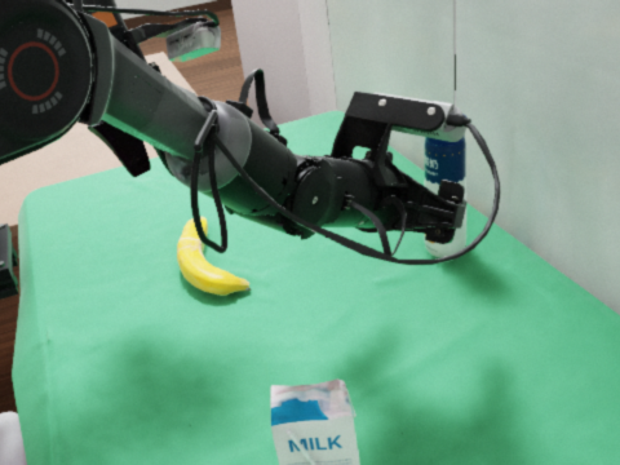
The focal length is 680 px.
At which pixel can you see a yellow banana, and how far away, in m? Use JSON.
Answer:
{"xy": [191, 264], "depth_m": 0.816}

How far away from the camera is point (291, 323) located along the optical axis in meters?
0.75

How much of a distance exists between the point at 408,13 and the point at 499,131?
0.23 meters

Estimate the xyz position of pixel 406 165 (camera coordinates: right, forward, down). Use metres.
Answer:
(0.147, 1.045, -0.101)

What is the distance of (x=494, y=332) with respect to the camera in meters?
0.71

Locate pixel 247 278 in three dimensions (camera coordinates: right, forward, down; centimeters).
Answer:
(-7.7, 83.4, 5.6)

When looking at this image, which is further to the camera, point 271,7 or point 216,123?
point 271,7

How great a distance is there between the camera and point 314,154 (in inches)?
43.93

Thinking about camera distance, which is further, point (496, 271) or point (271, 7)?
point (271, 7)

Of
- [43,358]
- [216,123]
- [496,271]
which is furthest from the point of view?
[496,271]

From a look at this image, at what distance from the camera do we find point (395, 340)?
713mm

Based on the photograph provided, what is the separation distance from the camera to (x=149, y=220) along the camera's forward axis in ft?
3.24

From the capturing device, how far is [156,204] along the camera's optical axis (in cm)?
102.5

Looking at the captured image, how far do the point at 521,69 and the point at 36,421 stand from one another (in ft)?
2.06

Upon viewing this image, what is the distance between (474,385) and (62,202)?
2.341 ft

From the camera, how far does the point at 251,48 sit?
1.92 meters

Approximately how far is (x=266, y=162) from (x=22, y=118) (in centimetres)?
18.9

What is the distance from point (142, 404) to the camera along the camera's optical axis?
26.39 inches
